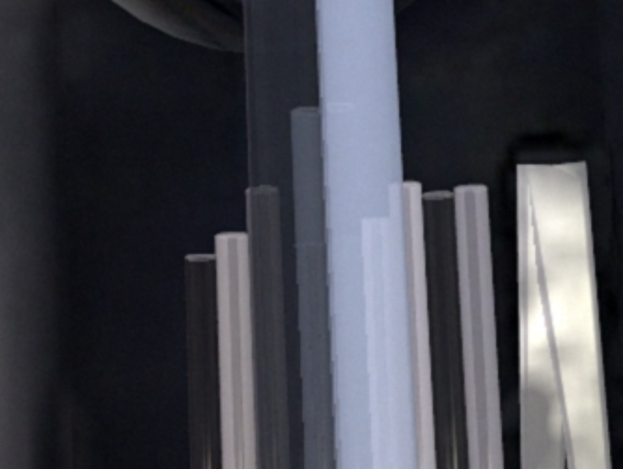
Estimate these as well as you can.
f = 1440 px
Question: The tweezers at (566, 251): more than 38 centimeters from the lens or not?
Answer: no

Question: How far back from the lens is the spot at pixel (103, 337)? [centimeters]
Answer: Close to 27.1 centimeters.

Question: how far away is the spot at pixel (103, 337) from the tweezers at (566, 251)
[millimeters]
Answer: roughly 87 millimeters

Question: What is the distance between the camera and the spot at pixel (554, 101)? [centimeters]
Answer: Somewhere near 27.4 centimeters.

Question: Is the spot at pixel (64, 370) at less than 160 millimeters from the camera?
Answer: no

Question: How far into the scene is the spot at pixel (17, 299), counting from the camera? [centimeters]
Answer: Roughly 22.8 centimeters from the viewpoint.

